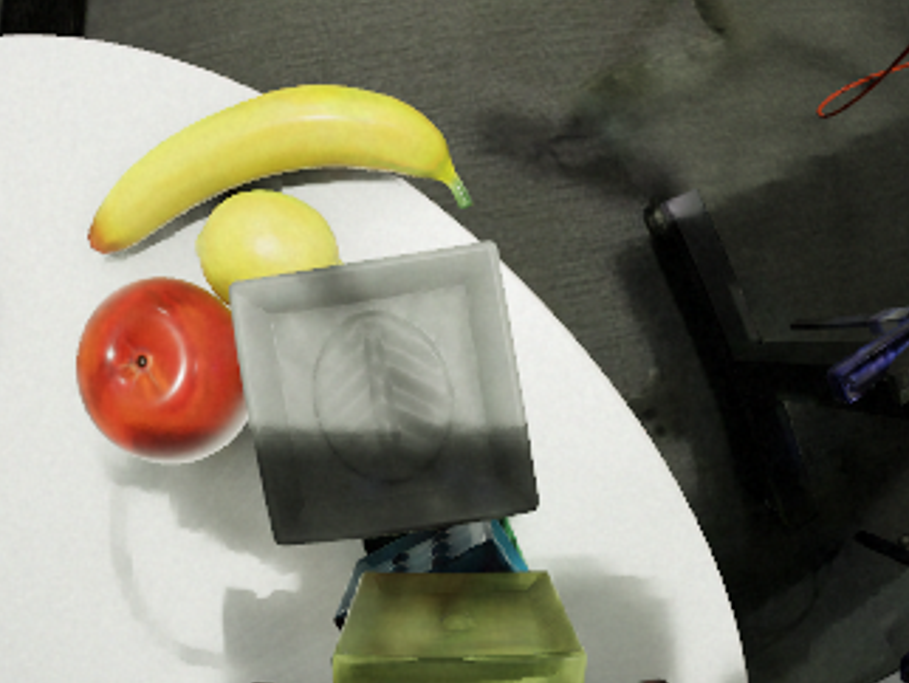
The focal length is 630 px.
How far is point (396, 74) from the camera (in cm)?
107.1
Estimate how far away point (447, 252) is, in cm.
12.2
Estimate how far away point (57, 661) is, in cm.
25.4
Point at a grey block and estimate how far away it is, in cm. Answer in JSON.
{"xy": [405, 371], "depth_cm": 12.1}
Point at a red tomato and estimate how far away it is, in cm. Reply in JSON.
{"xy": [170, 402], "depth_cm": 20.3}
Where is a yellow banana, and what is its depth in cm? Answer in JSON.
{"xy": [218, 167], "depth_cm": 25.4}
